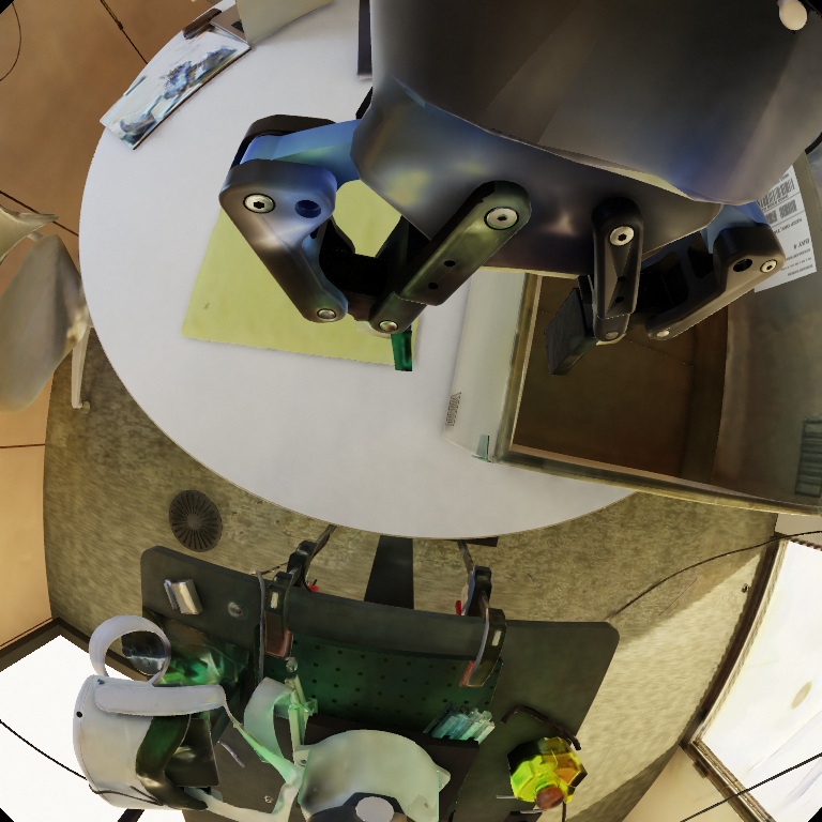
**Question:** Hey, is the white curved band within 800 mm of your fingertips right now? (Y/N)
**Answer:** Y

**Question:** Hey, is the metal bracket within 890 mm of your fingertips right now? (Y/N)
**Answer:** Y

**Question:** Hey, is the spot at (382, 236) within 900 mm of your fingertips right now? (Y/N)
**Answer:** Y

**Question:** Hey, is the spot at (122, 735) within 900 mm of your fingertips right now? (Y/N)
**Answer:** Y

**Question:** Hey, is the spot at (291, 496) within 200 mm of your fingertips right now? (Y/N)
**Answer:** N

